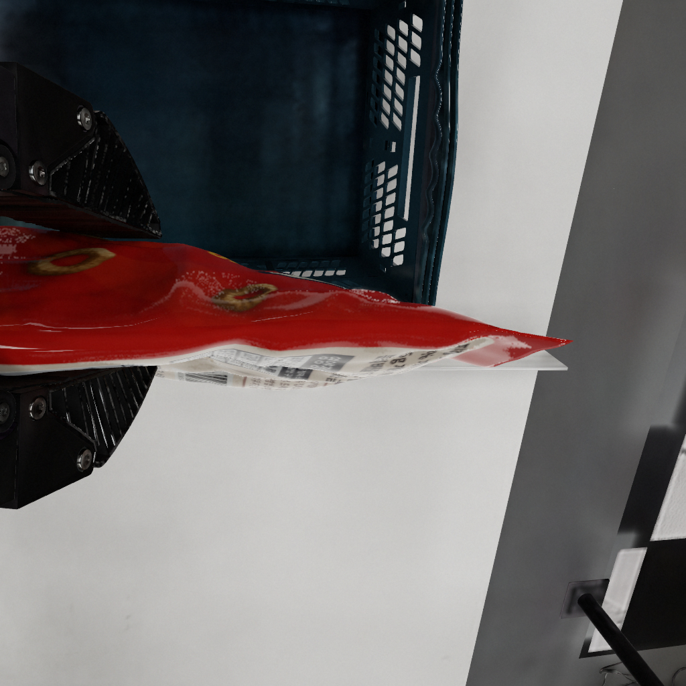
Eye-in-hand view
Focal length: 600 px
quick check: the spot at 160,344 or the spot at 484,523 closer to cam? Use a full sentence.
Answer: In the comparison between the spot at 160,344 and the spot at 484,523, the closer to the camera is the spot at 160,344.
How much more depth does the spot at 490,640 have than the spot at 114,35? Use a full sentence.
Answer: The spot at 490,640 is farther from the camera than the spot at 114,35 by 1428 mm.
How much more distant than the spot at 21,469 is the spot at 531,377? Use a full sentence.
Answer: How much farther the spot at 531,377 is than the spot at 21,469 from the camera: 475 mm.
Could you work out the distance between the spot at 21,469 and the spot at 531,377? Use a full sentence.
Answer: From the spot at 21,469 to the spot at 531,377 it is 538 mm.
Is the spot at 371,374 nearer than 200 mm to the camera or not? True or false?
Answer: true
